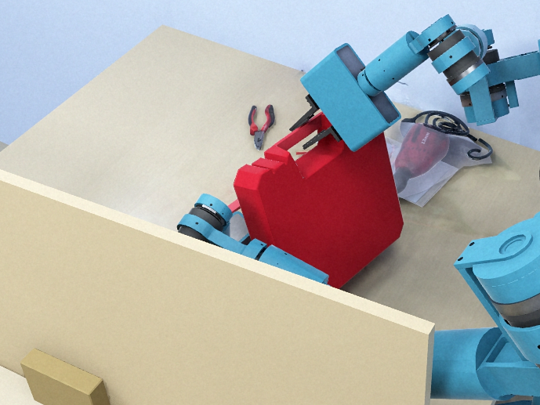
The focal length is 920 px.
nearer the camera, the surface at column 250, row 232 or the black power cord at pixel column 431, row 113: The surface at column 250, row 232
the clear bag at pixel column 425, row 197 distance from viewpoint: 6.0 feet
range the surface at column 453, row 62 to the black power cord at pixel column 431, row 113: 2.3 feet
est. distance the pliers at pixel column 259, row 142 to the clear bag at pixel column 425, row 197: 1.3 feet
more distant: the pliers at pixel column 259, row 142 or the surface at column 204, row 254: The pliers at pixel column 259, row 142
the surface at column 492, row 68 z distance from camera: 5.0 feet
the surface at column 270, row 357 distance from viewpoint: 3.7 feet
